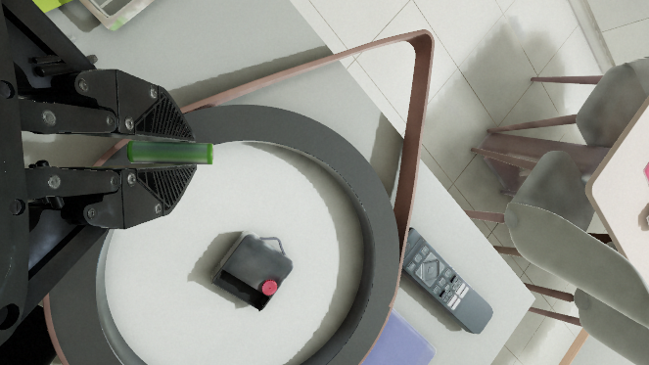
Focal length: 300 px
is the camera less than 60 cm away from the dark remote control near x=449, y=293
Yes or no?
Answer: Yes.
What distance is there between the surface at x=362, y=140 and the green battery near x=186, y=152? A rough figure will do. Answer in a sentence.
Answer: It's about 20 cm.
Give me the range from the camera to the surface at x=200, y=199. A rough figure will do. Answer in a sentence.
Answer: The camera is 26 cm from the surface at x=200, y=199.
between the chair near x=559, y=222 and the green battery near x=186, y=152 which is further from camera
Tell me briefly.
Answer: the chair
